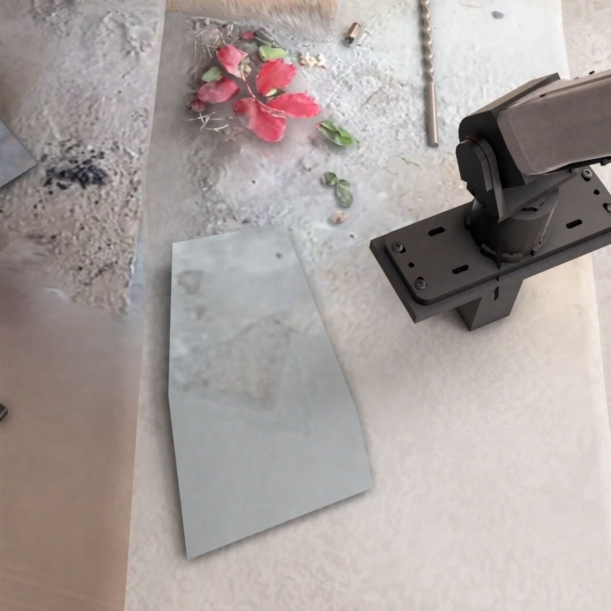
Prompt: Report the depth difference of the red flower at (215, 90) with respect to pixel (583, 136). [m] Just the number.
Response: 0.377

Prompt: Report the depth difference of pixel (164, 211) with respect to pixel (53, 252). [m] Just the number.
Response: 0.173

Prompt: How far are the red flower at (215, 90) and the green leaf at (345, 193) from each other in m? Just the number.
Response: 0.161

Prompt: What's the distance between the grey sheet at (235, 459) and pixel (313, 348) in m? Just the number.
Response: 0.125

Prompt: Estimate the distance from the camera to the grey sheet at (235, 459). [m] Just the number.
Response: 1.150

Prompt: What's the distance from my viewpoint to the green leaf at (345, 193) in m? Just the number.
Response: 1.304

Prompt: distance from camera to pixel (313, 348) in m? Just the number.
Response: 1.206

Prompt: Kindly provide the distance between pixel (583, 136) and pixel (236, 475). [m] Just the number.
Response: 0.406

